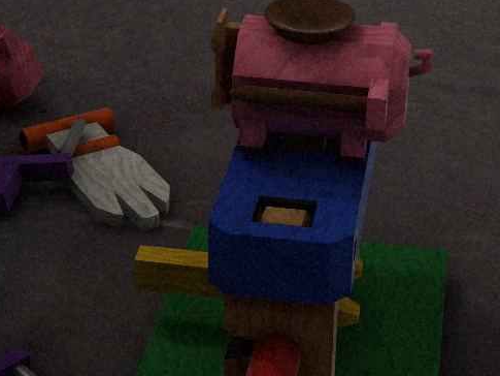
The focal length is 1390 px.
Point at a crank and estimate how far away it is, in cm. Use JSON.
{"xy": [278, 357], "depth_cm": 53.9}
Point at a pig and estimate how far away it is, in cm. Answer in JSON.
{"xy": [287, 70], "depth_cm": 55.8}
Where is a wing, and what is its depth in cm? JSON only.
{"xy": [97, 158], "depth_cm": 78.2}
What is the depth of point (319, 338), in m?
0.552
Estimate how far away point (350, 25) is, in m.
0.560
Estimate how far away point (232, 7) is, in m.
1.010
